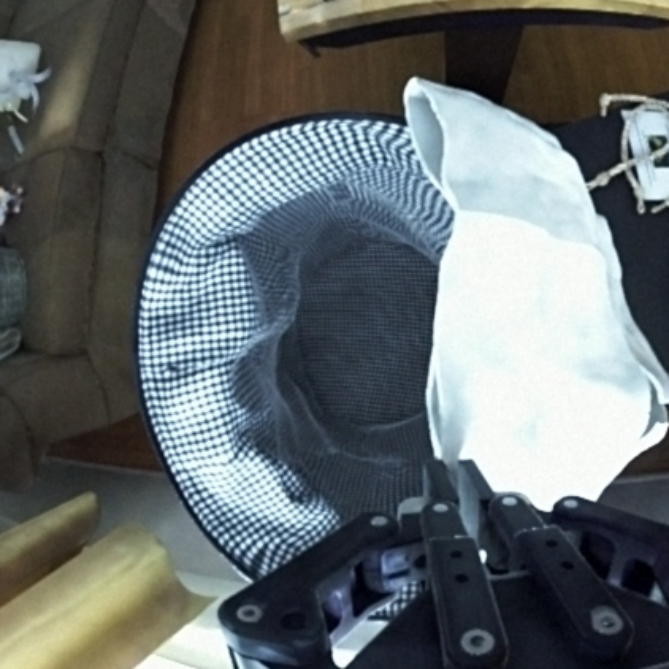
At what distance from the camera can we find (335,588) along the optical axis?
0.087 meters

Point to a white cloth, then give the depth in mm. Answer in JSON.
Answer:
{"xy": [527, 295], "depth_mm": 190}

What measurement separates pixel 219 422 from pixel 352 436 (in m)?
0.367

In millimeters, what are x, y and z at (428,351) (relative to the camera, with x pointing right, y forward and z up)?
(155, 683, -27)

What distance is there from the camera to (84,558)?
16.99 inches

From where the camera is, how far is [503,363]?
0.178m

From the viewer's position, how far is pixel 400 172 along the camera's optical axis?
1.046 ft

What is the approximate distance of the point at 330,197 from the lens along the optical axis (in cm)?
49.7

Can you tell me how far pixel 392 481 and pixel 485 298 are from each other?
13.00 inches

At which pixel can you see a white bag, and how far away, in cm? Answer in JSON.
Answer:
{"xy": [8, 78], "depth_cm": 80.0}

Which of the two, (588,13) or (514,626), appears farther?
(588,13)

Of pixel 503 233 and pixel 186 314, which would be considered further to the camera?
pixel 186 314

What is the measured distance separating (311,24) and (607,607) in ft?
1.893

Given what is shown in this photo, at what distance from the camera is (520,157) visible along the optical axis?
200 millimetres

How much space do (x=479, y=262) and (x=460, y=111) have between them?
82 mm

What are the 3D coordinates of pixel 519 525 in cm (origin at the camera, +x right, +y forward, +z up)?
(4.9, 9.7, -5.1)

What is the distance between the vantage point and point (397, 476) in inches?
18.25

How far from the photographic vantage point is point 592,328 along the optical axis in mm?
207

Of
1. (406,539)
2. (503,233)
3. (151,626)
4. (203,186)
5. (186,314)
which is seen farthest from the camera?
(151,626)
